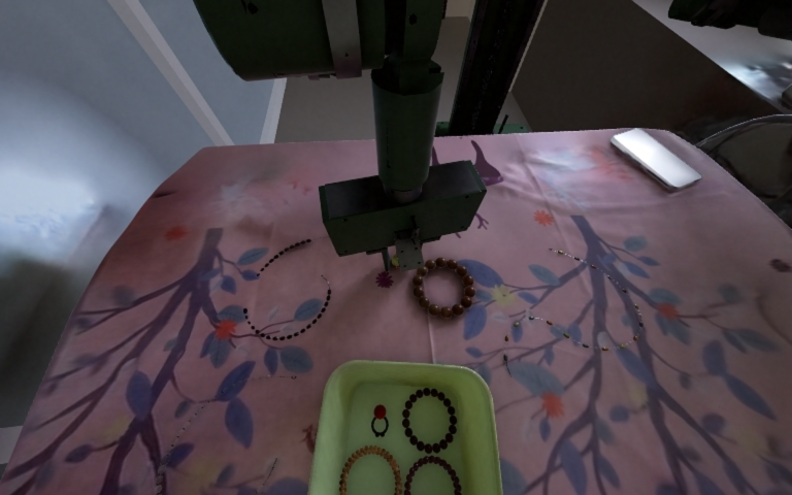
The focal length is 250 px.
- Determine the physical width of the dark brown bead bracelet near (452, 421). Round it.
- I'd put it at 0.06 meters.
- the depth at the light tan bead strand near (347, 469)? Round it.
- It's about 0.26 meters away.
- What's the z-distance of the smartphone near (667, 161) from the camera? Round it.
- About 0.49 meters from the camera.
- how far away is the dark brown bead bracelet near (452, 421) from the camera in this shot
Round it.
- 0.28 meters, roughly.
